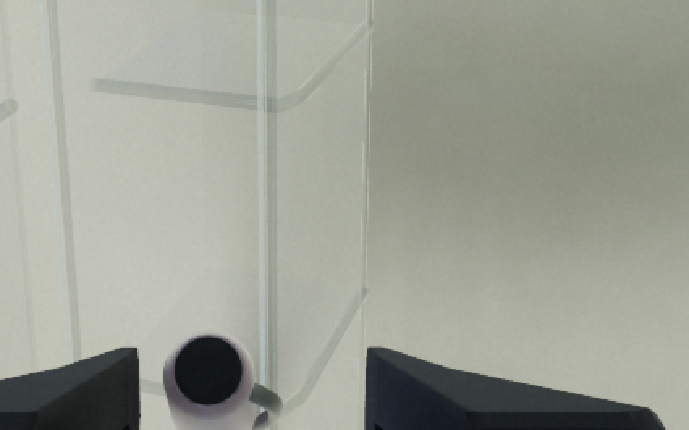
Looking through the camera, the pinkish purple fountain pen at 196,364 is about 7.1 inches away.
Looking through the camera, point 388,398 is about 6.8 inches away.
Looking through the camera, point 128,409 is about 7.1 inches away.
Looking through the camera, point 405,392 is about 6.3 inches away.
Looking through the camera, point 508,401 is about 5.2 inches away.
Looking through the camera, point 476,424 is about 4.9 inches away.
